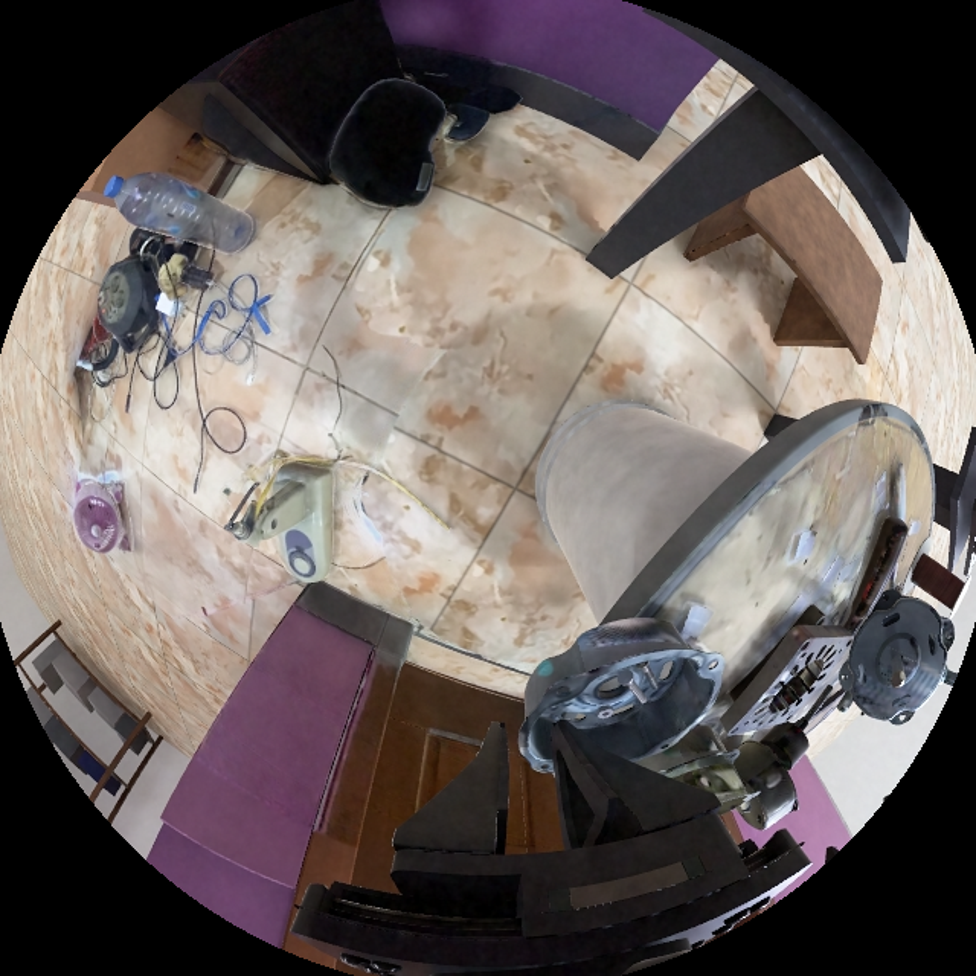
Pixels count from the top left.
**What's the straight-line gap from fingertip to the square stator plate at x=743, y=712? Measure in centimetres. Tell me briefly.**
Looks like 12.5 cm.

**Looking at the image, is the surface at x=743, y=723 situated on the gripper's left or right? Answer in a sentence.**
I'd say right.

**Relative to the hand, does the surface at x=691, y=636 fall on the left or right? Answer in a sentence.**
The answer is right.

**How far does the surface at x=633, y=453 sit from the gripper fingertips? Measure in centimetres. Tell me briefly.**
About 29.3 cm.

**How should the TCP move vertically in its camera image, up or down, to point straight at the surface at x=691, y=636? Tell me briefly.**
Needs to go up.

